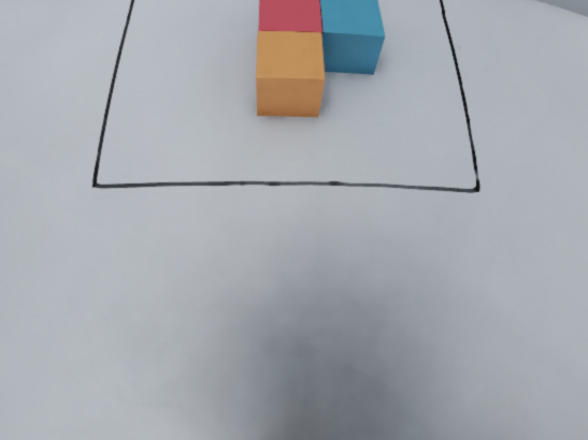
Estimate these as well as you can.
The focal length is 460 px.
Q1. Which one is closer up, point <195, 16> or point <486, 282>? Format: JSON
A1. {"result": "point <486, 282>"}

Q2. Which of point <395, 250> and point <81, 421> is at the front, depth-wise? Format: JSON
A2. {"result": "point <81, 421>"}

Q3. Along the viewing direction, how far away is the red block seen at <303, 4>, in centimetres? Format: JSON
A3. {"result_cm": 28.8}

